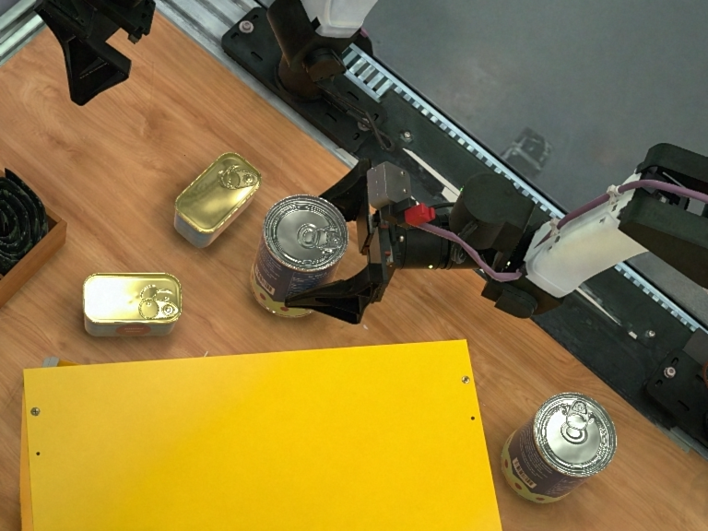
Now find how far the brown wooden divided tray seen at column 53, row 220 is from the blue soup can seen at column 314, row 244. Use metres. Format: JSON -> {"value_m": 0.27}
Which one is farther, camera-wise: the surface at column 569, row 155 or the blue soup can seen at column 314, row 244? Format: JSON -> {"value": "surface at column 569, row 155"}
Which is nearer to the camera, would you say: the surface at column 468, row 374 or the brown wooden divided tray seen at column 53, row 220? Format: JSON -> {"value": "surface at column 468, row 374"}
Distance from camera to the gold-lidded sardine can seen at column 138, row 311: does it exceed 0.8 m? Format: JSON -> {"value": true}
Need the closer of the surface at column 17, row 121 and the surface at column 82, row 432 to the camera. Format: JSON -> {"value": "surface at column 82, row 432"}
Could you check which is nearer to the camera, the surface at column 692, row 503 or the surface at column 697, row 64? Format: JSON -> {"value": "surface at column 692, row 503"}
